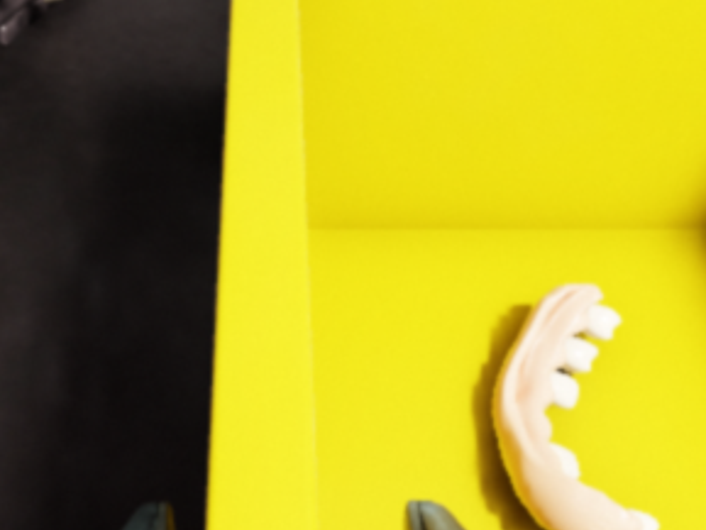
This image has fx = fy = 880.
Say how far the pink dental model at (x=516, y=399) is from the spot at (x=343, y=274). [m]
That's roughly 0.048 meters.

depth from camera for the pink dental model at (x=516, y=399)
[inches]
Estimated at 6.7 inches.

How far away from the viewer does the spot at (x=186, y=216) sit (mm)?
It's 210 millimeters away.

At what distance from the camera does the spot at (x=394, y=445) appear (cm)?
Estimated at 16.8 centimeters.

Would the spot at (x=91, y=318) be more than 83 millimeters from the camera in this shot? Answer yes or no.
yes

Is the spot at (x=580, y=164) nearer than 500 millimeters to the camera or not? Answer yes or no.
yes

